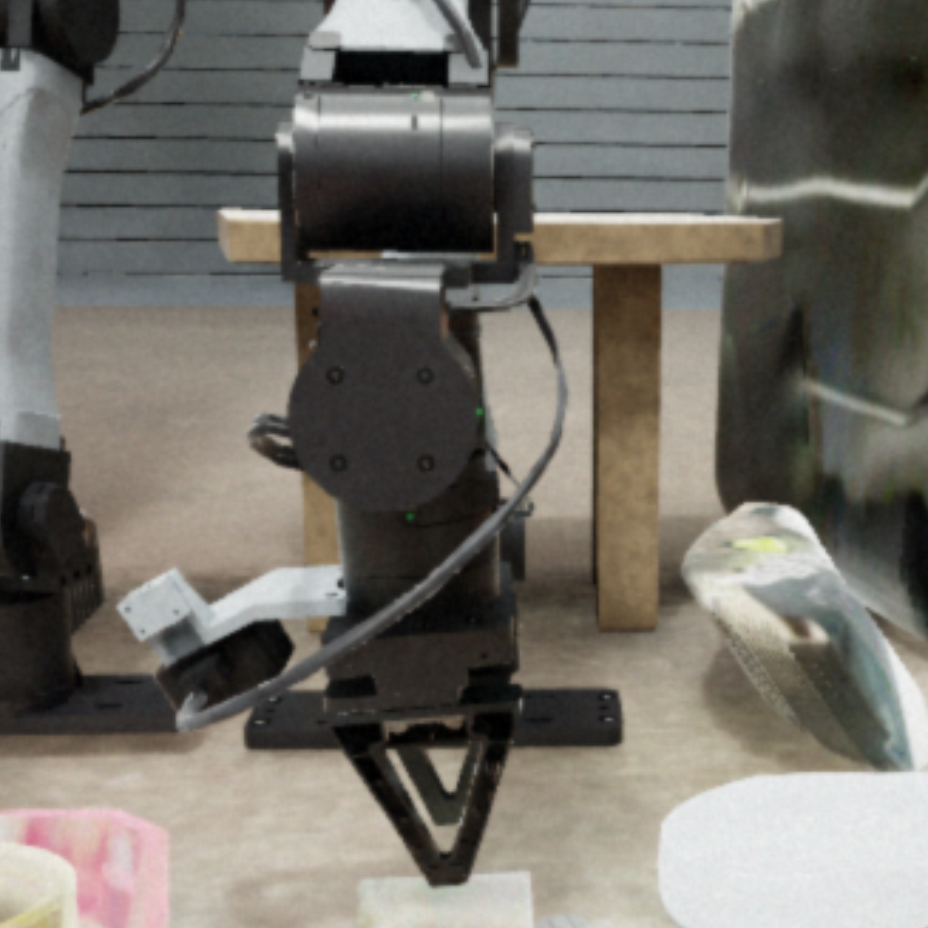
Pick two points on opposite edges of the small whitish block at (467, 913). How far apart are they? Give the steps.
Real size: about 6.5 cm
Edges: (357, 919), (530, 910)
Apparent size = sqrt((530 - 357)^2 + (919 - 910)^2) = 173 px
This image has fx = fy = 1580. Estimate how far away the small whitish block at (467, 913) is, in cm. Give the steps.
Distance from the camera = focal length * real size / apparent size = 1580 * 6.5 / 173 = 59.4 cm
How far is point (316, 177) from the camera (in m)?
0.524
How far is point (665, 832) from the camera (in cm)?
64.8
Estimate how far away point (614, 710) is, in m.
0.863
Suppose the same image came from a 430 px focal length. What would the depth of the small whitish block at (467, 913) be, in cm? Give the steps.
Distance from the camera = focal length * real size / apparent size = 430 * 6.5 / 173 = 16.2 cm
